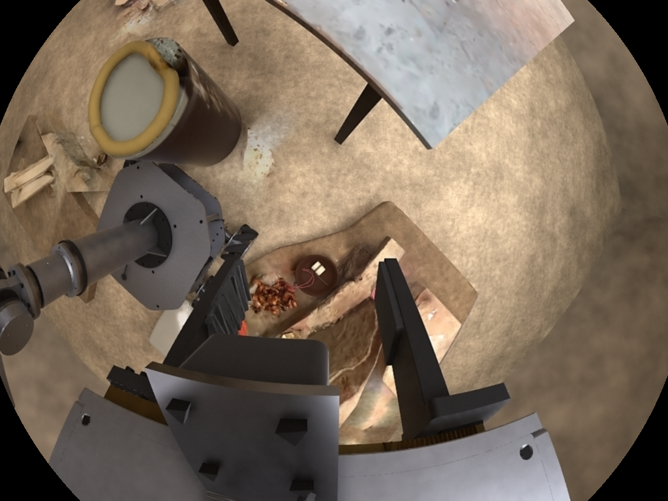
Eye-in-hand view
From the camera's point of view, which is nearer: the dark brown bowl seen at (333, 278) or the yellow oval ring seen at (150, 132)? Format: JSON

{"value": "yellow oval ring"}

Which object has the greater depth, the point at (102, 255) or the point at (273, 301)? Format: JSON

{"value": "point at (273, 301)"}

Tell me how far into the scene the point at (282, 6) sits, measured from the camera. Give it in inches. Format: JSON

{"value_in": 6.2}

So how far away from us is the point at (209, 328) in this picture in inches? Format: JSON

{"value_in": 3.4}

Which has the larger depth value, the point at (509, 51) or the point at (216, 274)? Format: JSON

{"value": "point at (509, 51)"}

